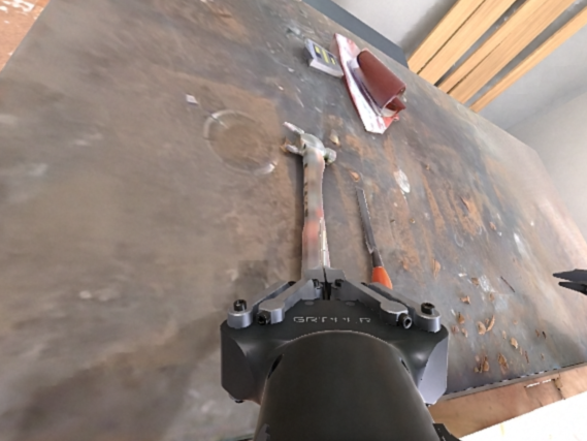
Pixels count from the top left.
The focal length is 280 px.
Compute the depth of the surface at (82, 282) in camera coordinates.
Options: 0.223 meters | 0.114 meters
Answer: 0.223 meters
Depth reading at the small printed box at pixel (313, 51)?
Options: 0.473 meters | 0.243 meters
Answer: 0.473 meters
Note to self: check how much farther the orange handled chisel at pixel (368, 234) is from the camera than the surface at (140, 164).
Options: 0.109 meters | 0.171 meters
Answer: 0.109 meters
